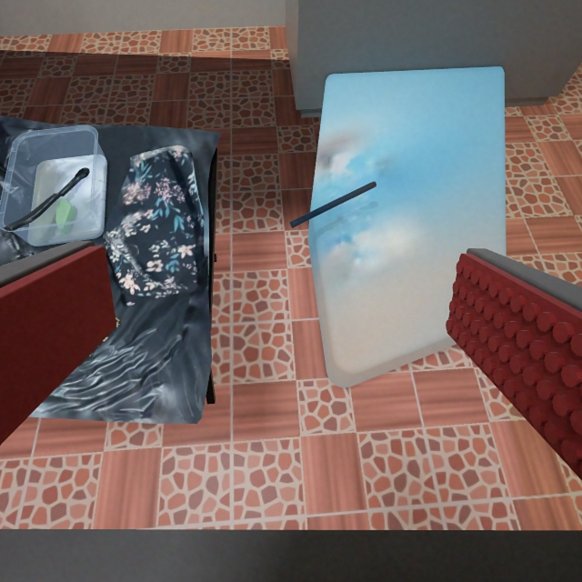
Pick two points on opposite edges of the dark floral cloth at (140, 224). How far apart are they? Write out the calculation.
True size ≈ 15.4 cm
Endpoints: (103, 232), (203, 213)
Size in the image = sqrt((203 - 103)^2 + (232 - 213)^2) = 102 px
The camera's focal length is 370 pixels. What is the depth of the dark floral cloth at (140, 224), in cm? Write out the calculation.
Depth = focal length * true size / size in the image = 370 * 15.4 / 102 = 55.9 cm
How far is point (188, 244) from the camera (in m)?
0.571
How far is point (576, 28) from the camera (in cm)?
107.7
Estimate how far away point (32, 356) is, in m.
0.064
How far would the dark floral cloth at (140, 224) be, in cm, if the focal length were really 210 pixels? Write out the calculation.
Depth = focal length * true size / size in the image = 210 * 15.4 / 102 = 31.7 cm
